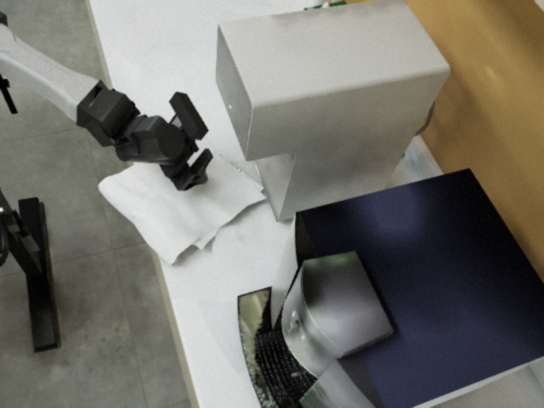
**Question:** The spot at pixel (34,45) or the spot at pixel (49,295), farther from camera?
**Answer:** The spot at pixel (34,45), I'd say.

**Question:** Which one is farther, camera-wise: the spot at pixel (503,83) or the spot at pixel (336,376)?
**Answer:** That would be the spot at pixel (503,83).

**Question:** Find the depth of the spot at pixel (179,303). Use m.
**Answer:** 0.956 m or so.

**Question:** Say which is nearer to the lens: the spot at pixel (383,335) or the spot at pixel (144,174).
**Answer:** Looks like the spot at pixel (383,335).

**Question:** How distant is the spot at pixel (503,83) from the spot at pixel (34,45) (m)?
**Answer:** About 2.153 m.

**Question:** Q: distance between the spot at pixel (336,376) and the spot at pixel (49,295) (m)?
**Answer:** I get 1.388 m.

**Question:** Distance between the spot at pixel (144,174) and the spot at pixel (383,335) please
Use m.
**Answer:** About 0.610 m, straight-line.

